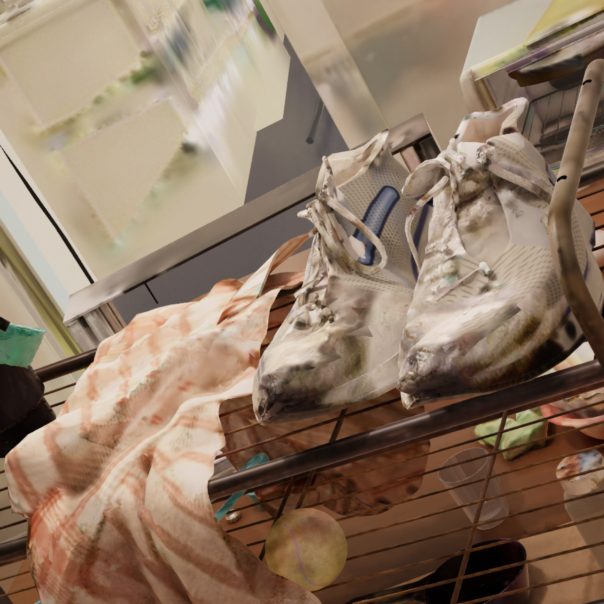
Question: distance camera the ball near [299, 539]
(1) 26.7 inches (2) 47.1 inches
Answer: (2) 47.1 inches

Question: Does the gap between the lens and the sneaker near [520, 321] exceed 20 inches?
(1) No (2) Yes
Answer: (2) Yes

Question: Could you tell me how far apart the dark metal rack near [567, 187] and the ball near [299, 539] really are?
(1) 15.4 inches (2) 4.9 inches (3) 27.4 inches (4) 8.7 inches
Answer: (1) 15.4 inches

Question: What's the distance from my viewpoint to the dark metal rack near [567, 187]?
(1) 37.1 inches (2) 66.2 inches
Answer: (1) 37.1 inches

